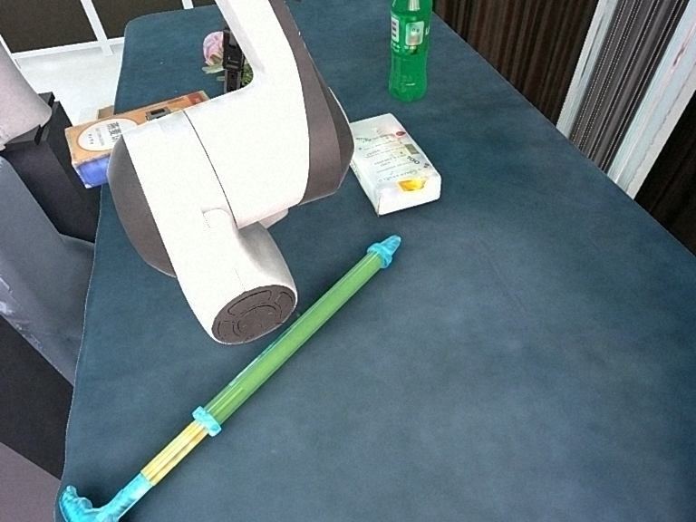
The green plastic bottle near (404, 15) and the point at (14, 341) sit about 70.8 cm from each other.
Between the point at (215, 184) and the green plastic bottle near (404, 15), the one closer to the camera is the point at (215, 184).
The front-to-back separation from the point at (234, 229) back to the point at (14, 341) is 26.1 cm.
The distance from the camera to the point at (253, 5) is 30.0 cm.
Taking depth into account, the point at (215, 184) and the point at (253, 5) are 11.7 cm apart.
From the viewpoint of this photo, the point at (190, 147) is 30.8 cm away.
